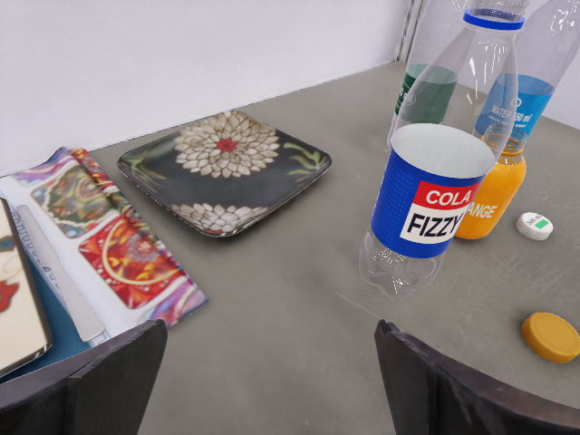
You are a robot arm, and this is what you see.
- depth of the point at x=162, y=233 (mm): 360
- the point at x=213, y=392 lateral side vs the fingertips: left
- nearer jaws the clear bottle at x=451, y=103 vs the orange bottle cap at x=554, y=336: clear bottle
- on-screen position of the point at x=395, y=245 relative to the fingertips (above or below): above
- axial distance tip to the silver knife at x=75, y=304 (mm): 98
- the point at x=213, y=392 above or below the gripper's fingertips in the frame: below
